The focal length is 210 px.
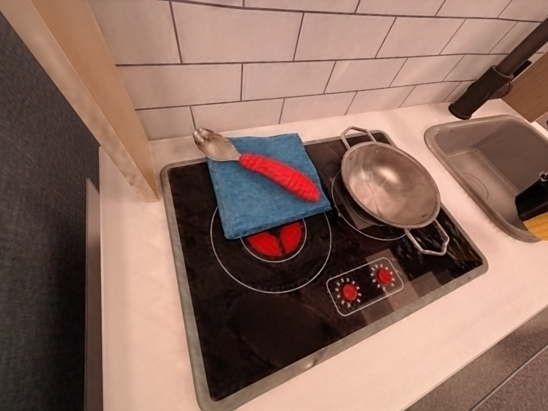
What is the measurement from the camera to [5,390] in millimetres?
150

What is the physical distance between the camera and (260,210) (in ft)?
0.609

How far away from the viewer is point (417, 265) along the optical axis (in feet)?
0.641

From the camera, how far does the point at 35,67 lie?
28.2 cm

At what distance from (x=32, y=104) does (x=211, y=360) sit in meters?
0.355

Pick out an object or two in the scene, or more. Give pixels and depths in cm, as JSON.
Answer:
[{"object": "silver wok", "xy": [383, 170], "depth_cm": 23.5}, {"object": "tap spout", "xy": [518, 56], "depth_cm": 26.9}, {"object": "red spoon", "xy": [304, 187], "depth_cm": 19.0}]

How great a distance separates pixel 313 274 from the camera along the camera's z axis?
17.5cm

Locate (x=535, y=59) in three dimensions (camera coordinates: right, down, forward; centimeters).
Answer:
(42.3, -23.6, 34.5)

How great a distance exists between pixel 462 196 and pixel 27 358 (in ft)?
1.483

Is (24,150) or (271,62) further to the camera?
(24,150)

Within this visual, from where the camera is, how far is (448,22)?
0.225 m

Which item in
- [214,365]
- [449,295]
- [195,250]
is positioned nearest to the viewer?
[214,365]

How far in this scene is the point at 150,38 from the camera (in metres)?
0.148

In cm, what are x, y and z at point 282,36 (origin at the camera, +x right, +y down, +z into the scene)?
(0.7, -14.1, 17.8)

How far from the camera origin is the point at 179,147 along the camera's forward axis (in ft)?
0.721

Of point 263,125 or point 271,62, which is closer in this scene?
point 271,62

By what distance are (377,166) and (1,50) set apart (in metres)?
0.426

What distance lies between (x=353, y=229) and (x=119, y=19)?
0.764 feet
